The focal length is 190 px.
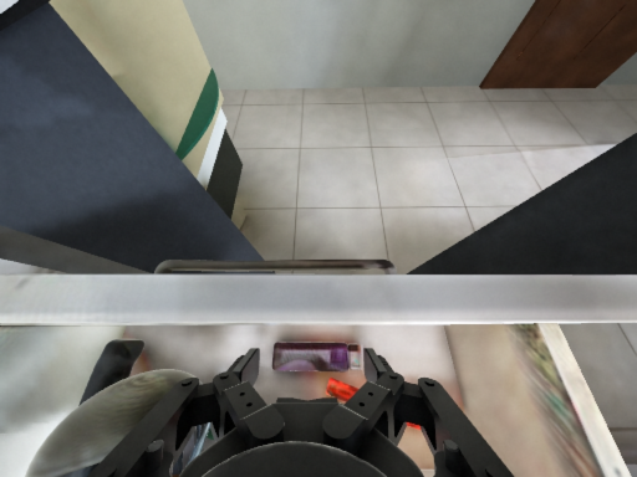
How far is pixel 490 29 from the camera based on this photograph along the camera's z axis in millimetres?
1157

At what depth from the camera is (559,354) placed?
101mm

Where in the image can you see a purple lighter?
(305,357)

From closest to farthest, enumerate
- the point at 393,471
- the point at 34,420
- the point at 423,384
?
1. the point at 393,471
2. the point at 423,384
3. the point at 34,420

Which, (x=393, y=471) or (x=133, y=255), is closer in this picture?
(x=393, y=471)

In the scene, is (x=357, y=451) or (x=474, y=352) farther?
(x=474, y=352)

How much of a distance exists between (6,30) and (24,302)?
0.529 feet

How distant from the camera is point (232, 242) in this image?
39.3 centimetres

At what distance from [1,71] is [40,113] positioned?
2.1 centimetres

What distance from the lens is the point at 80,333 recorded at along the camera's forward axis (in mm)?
153

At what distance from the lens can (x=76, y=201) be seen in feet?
0.478

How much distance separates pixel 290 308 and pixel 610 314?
0.123 meters

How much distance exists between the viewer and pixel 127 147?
180 mm

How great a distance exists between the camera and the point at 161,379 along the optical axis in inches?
4.93

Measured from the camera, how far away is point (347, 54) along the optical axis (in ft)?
4.138

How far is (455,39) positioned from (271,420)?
1.937 metres

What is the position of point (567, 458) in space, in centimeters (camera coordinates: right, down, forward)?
(12.2, 10.8, 9.4)

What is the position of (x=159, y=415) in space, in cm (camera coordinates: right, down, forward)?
(-7.1, 7.9, 8.6)
